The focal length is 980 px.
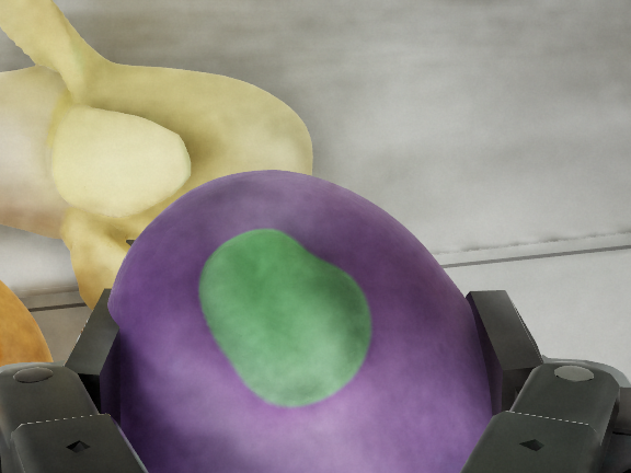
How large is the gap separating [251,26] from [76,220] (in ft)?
0.304

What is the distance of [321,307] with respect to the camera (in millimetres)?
140

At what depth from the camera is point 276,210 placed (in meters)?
0.152

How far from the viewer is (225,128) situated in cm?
27.7

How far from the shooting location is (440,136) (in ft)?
1.066

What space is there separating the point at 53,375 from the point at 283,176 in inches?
2.05

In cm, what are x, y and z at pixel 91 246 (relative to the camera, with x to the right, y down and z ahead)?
(-6.6, 0.3, 28.8)

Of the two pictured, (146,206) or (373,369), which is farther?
(146,206)

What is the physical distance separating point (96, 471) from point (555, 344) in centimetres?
22.8

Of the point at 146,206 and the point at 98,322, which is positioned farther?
the point at 146,206

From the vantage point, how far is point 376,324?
0.472 feet

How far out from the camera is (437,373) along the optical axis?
14.4 cm

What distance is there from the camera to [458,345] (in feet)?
0.493

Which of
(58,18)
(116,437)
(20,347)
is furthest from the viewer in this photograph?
(58,18)

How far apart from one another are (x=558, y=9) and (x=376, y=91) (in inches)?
2.70

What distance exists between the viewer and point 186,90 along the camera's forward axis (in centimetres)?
27.9

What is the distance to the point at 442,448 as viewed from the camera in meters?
0.142

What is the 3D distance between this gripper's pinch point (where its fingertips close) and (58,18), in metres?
0.136

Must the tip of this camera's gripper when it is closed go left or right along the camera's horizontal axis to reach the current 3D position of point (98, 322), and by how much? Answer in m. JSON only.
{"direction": "left", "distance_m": 0.033}

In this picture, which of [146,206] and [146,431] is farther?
[146,206]

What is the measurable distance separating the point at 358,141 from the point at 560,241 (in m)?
0.073

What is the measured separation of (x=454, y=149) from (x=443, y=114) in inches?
0.52

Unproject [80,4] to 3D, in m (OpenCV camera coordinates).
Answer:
(-0.076, -0.075, 0.317)

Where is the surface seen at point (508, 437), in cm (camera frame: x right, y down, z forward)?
(2.1, 2.1, 10.5)

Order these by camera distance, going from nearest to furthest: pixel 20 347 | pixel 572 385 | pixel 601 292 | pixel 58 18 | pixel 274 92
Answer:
1. pixel 572 385
2. pixel 20 347
3. pixel 58 18
4. pixel 601 292
5. pixel 274 92

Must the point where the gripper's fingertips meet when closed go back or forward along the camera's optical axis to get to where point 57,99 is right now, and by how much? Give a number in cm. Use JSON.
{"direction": "forward", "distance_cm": 9.5}

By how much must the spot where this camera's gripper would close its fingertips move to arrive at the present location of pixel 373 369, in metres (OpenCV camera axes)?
(0.010, 0.001, -0.039)
